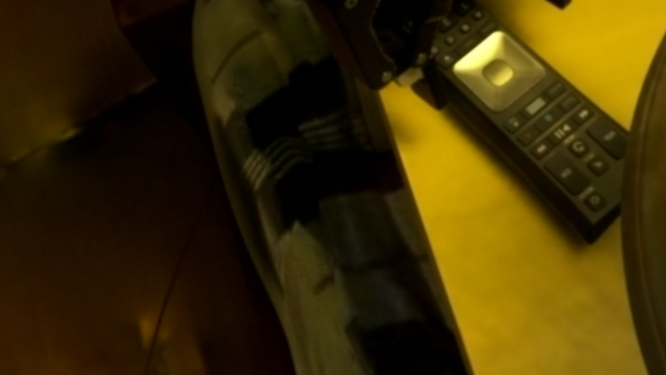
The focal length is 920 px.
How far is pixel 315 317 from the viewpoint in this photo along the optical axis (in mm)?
897

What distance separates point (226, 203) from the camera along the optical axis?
1165mm

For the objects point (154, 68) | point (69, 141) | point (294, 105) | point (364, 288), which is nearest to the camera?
point (364, 288)

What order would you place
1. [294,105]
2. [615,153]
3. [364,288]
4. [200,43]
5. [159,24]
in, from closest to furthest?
[615,153], [364,288], [294,105], [200,43], [159,24]

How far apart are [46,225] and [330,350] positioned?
953 mm

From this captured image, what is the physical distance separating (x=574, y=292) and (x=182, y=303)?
1222 mm

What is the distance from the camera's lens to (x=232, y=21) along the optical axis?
104.3 centimetres

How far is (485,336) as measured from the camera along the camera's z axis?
0.429m

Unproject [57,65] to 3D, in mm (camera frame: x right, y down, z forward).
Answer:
(-546, -242, 1790)

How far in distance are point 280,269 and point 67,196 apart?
866 millimetres

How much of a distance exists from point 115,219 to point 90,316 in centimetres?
18.0

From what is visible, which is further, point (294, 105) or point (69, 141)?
point (69, 141)

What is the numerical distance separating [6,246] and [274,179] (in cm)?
90.6

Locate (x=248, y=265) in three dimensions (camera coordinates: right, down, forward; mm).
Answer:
(-105, 96, 1133)

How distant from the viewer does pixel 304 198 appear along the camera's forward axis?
3.074ft

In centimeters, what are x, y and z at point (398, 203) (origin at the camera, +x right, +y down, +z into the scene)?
(6.4, 1.6, 90.4)

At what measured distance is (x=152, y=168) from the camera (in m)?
1.682

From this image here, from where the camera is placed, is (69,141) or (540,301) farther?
(69,141)

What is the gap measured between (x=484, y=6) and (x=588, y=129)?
87mm

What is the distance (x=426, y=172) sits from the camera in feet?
1.511

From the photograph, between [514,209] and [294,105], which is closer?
[514,209]

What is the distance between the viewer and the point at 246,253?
44.83 inches

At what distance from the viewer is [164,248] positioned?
162.4 cm
